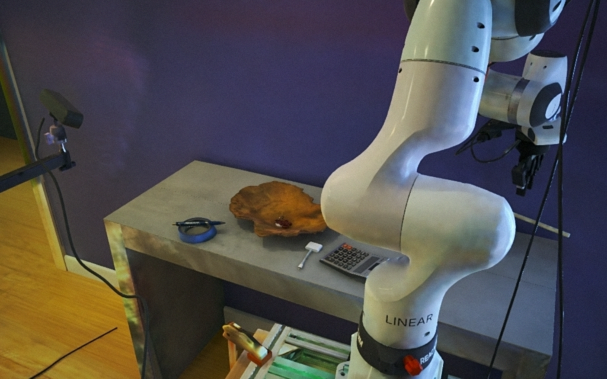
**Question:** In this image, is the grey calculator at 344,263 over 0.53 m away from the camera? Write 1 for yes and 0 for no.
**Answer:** 1

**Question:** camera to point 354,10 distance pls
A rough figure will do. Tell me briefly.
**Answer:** Somewhere near 1.3 m.

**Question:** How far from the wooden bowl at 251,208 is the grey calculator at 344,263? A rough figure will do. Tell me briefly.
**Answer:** Roughly 0.4 m.

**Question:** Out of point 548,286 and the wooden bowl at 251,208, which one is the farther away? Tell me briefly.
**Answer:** Probably the wooden bowl at 251,208.

